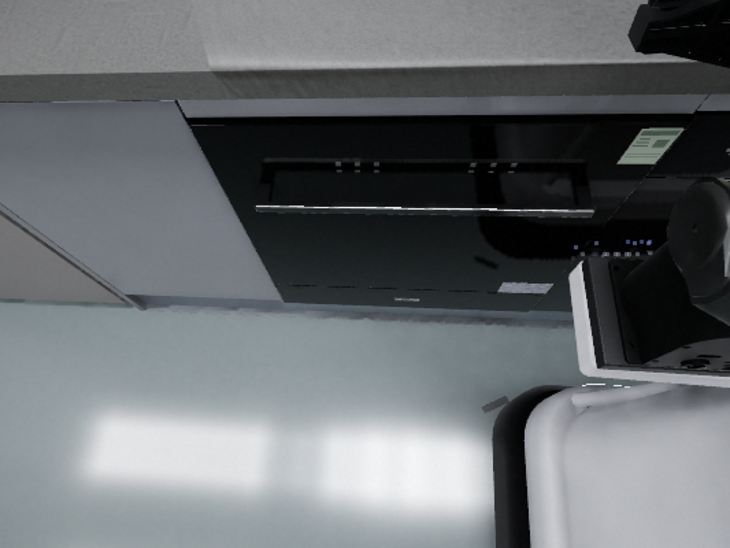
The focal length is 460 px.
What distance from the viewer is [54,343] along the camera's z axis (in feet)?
4.009

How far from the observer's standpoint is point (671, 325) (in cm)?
34.1

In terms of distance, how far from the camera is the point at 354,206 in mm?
632

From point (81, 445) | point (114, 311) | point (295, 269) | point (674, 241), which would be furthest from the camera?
point (114, 311)

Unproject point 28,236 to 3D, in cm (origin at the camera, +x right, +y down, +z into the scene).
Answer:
(-67.7, -7.6, 87.4)

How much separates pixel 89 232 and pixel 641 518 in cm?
97.8

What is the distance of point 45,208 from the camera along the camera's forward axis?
2.520 ft

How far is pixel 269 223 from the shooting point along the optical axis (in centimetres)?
76.4

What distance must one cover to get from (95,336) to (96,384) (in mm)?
138

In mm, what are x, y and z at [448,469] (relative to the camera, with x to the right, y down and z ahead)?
(191, 451, 1067)

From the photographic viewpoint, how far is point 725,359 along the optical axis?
35.1cm

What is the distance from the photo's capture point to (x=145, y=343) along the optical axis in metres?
1.214

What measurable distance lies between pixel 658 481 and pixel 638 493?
0.038 m

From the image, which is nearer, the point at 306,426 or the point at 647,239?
the point at 647,239

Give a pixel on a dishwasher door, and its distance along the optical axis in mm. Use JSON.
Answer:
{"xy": [506, 234], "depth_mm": 764}

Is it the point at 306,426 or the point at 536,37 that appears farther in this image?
the point at 306,426

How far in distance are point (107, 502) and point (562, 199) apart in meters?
1.172

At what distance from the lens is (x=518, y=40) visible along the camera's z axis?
0.456 m
